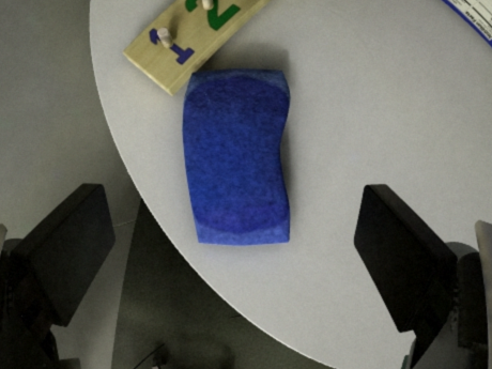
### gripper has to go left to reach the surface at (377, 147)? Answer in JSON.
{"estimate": false}

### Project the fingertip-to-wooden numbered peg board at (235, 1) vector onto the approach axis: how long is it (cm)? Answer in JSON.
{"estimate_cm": 12.6}

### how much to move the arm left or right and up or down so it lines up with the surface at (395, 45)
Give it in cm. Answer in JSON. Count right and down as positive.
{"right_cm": 12.7, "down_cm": -6.7}

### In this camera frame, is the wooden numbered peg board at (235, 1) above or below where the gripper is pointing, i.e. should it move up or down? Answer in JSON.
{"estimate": "up"}

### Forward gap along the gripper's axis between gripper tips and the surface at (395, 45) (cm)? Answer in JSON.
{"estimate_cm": 13.2}

